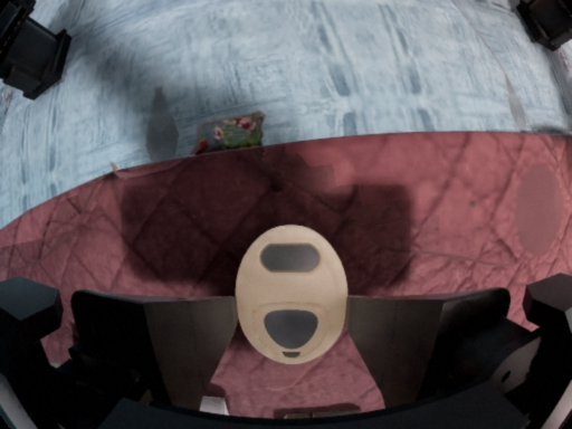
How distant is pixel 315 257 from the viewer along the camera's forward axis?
0.10m

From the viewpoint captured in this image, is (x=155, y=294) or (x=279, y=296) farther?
(x=155, y=294)

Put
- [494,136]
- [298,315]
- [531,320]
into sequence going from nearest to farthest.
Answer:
[531,320] < [298,315] < [494,136]

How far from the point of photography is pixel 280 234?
10.5 cm

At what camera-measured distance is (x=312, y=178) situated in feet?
0.47

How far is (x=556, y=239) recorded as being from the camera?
5.00 inches

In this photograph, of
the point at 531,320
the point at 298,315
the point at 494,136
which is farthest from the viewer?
the point at 494,136

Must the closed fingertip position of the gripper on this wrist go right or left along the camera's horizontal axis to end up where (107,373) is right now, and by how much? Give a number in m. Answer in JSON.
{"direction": "left", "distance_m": 0.047}

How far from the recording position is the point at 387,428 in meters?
0.02

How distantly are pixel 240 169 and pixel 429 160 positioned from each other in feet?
0.41

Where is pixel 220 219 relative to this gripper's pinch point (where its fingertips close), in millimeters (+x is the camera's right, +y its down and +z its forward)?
(-45, -42, 32)

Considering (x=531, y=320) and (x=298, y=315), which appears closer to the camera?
(x=531, y=320)

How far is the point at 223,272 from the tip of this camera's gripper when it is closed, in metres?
0.06

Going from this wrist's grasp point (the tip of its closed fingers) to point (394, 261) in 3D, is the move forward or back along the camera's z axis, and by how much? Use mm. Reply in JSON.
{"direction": "forward", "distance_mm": 30}

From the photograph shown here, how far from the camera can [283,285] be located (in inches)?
4.06

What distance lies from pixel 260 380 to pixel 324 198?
0.14 metres

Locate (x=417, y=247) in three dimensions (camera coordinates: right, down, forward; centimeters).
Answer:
(8.8, 2.2, 14.4)

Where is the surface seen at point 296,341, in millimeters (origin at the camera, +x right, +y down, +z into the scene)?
(5, 61, 104)

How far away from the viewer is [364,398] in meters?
0.15

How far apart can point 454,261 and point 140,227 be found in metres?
0.23

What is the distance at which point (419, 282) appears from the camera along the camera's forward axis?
0.14 meters

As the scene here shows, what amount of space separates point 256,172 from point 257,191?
0.46 inches

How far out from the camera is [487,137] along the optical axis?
0.13m

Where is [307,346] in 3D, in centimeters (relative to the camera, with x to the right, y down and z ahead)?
(1.1, 6.4, 10.4)

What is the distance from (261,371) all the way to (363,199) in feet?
0.47

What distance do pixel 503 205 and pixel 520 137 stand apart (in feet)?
0.21

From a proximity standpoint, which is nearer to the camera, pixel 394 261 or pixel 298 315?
pixel 298 315
